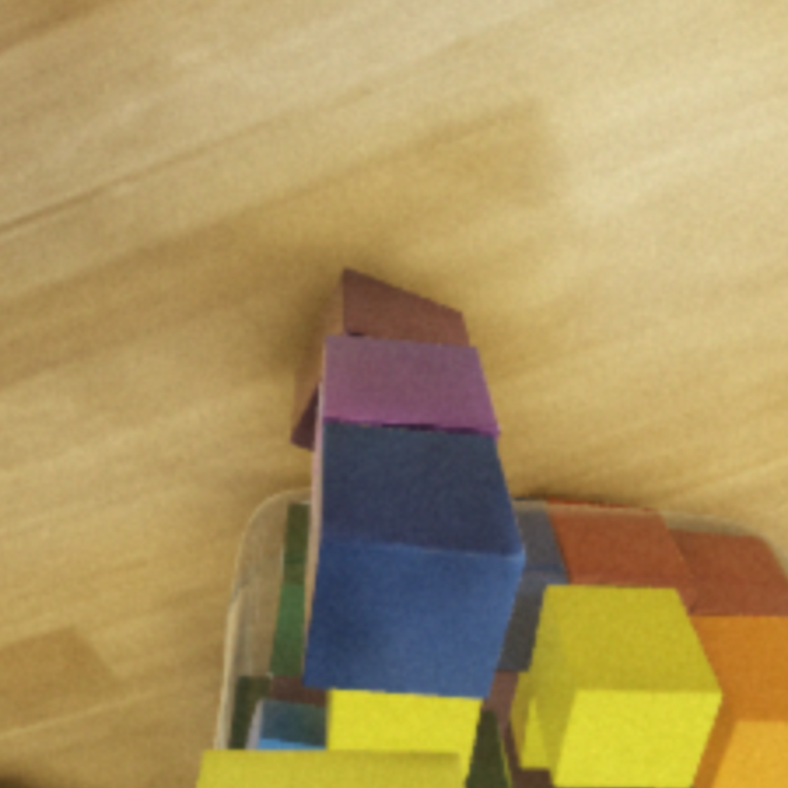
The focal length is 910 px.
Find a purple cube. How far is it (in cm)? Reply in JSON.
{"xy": [358, 365], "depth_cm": 14.1}
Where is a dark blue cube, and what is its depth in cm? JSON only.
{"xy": [425, 632], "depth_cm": 11.3}
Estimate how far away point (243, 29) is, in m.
0.151
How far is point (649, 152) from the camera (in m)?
0.162
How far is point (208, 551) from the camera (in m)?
0.206
